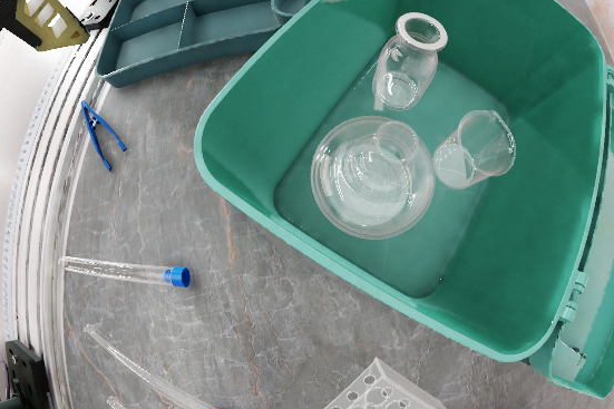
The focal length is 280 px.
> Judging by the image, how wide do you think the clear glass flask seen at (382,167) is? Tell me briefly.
0.077 metres or so.
